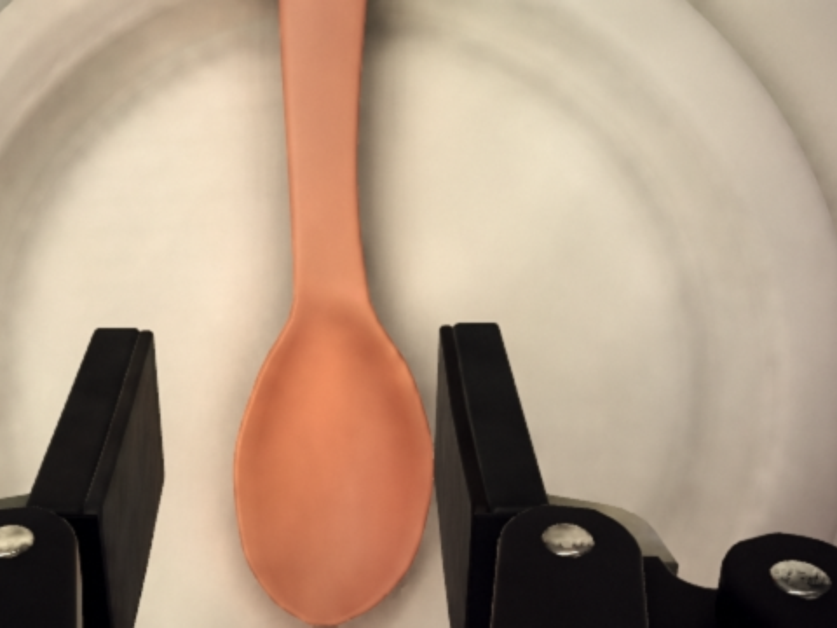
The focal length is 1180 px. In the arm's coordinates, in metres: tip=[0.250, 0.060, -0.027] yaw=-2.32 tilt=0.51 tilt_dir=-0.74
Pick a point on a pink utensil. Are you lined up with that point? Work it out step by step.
Pink utensil: pixel (339, 484)
Where the gripper would land: (304, 409)
Error right in the image ~ 0.006 m
Error up in the image ~ -0.014 m
Image right, in the arm's axes = (cos(yaw), sin(yaw)) = (cos(-2.32), sin(-2.32)) = (-0.681, -0.732)
Image up, in the arm's axes = (-sin(yaw), cos(yaw)) = (0.732, -0.681)
Move = error right * image right + error up * image up = 0.006 * (-0.681, -0.732) + (-0.014) * (0.732, -0.681) = (-0.014, 0.005) m
Goal = tip + move = (0.250, 0.060) + (-0.014, 0.005) = (0.236, 0.065) m
Distance to move = sqrt((-0.014)**2 + 0.005**2) = 0.015 m
Lined up (within 0.02 m)? 0.015 < 0.02, so yes
